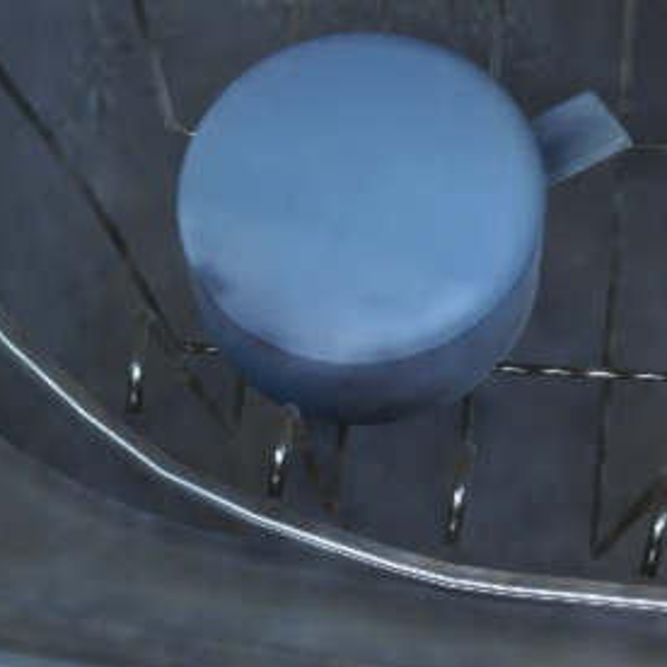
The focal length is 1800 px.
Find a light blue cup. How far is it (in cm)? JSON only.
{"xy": [416, 288], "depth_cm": 35.0}
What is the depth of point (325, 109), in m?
0.36
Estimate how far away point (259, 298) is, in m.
0.35
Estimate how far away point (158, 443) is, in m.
0.45
